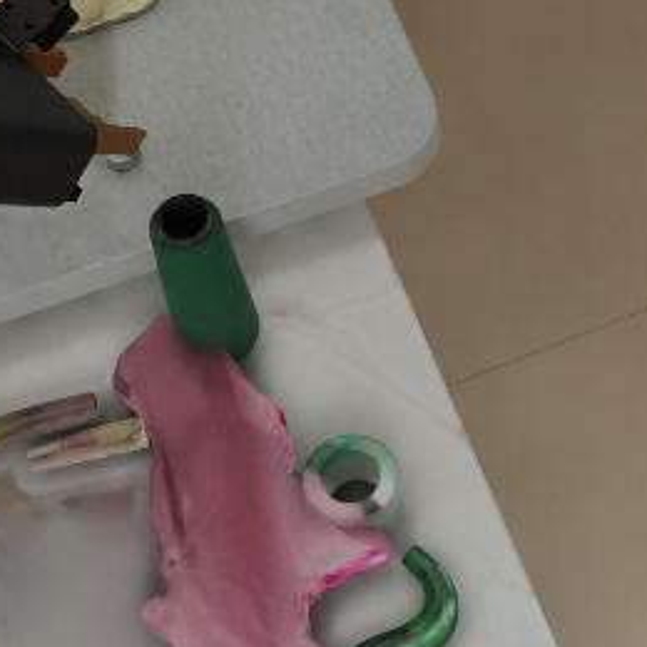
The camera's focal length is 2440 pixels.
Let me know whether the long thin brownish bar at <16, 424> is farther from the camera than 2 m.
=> no
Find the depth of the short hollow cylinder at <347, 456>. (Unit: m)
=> roughly 1.26 m
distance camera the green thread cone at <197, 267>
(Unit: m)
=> roughly 1.25 m
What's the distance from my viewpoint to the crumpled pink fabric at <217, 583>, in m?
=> roughly 1.23 m
